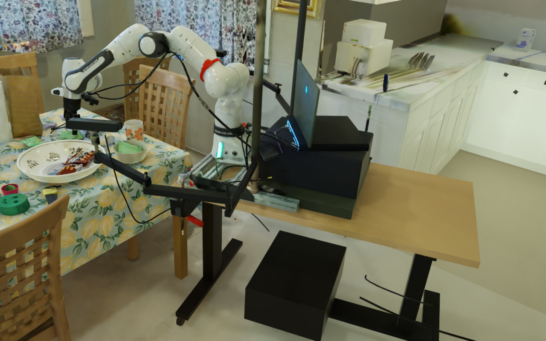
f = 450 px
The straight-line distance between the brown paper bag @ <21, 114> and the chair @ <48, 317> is 3.4 feet.
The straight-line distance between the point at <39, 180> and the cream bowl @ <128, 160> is 1.2 feet.
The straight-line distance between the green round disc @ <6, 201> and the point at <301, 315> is 4.0 feet.
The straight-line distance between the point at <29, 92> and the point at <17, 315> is 3.5 feet.
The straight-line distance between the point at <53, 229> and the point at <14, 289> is 0.7 feet.
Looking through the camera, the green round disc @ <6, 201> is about 5.2 feet away.
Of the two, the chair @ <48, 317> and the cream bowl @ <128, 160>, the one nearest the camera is the chair.
